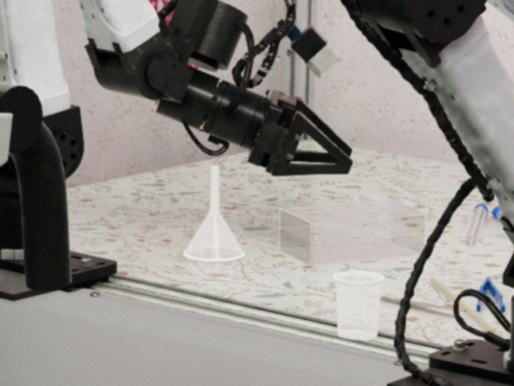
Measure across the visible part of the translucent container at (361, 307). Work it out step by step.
Real size: about 3.8 cm
Edges: (336, 305), (379, 305)
Size in the image = 379 - 336 = 43 px
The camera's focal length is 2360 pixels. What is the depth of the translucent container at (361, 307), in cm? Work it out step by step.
Distance = focal length * real size / size in the image = 2360 * 3.8 / 43 = 208.6 cm
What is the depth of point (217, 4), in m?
2.393
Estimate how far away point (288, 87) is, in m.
3.061
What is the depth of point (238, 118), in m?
2.382
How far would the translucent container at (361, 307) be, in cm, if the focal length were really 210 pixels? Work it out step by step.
Distance = focal length * real size / size in the image = 210 * 3.8 / 43 = 18.6 cm
